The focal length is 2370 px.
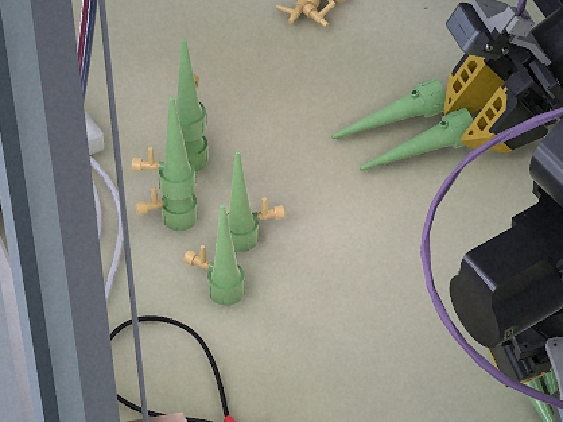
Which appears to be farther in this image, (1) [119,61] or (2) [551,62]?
(1) [119,61]

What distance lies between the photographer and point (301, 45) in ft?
6.938

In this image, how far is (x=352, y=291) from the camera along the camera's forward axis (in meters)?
1.919

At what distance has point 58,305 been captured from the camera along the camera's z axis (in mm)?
974

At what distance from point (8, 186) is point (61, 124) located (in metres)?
0.090

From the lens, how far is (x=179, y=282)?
192.9cm

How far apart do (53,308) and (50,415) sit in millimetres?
96

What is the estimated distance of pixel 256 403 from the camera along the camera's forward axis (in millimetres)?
1844

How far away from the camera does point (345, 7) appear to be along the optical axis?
7.045 feet

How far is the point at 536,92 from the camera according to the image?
1966 millimetres

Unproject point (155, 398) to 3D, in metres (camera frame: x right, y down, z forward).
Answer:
(-0.098, 0.146, 1.849)

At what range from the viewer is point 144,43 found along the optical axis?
2119 millimetres

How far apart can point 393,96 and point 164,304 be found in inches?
11.95

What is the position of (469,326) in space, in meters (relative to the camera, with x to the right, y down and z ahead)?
(0.132, 0.081, 1.658)

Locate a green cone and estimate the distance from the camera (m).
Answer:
(230, 289), 1.897 m

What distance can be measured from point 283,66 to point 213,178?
14.8 centimetres

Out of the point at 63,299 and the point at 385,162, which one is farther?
the point at 385,162

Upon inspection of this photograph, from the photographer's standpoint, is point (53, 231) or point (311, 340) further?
point (311, 340)
